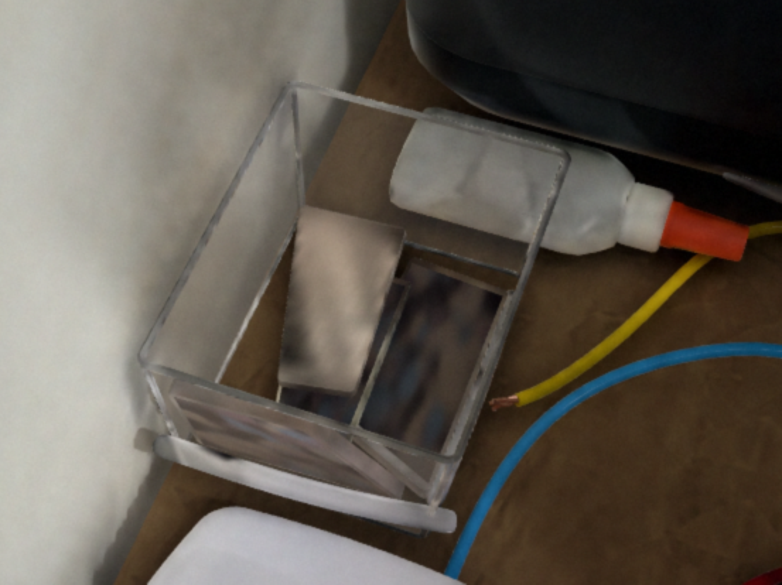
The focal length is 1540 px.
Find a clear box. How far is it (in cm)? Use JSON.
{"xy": [511, 184], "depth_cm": 45.1}
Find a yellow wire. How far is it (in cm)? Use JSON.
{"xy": [532, 393], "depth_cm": 44.0}
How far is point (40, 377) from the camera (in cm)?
34.4
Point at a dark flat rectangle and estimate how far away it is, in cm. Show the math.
Position in the image: (456, 312)
Edges: (390, 343), (477, 375)
Apparent span = sqrt((477 - 390)**2 + (375 - 343)**2) = 93 px
Actual span ~ 2.7 cm
Distance from the camera = focal length * actual span / apparent span = 1540 * 2.7 / 93 = 44.7 cm
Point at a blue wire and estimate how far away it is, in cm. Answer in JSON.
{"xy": [574, 400], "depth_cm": 43.5}
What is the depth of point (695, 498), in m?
0.425
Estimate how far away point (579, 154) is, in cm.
47.8
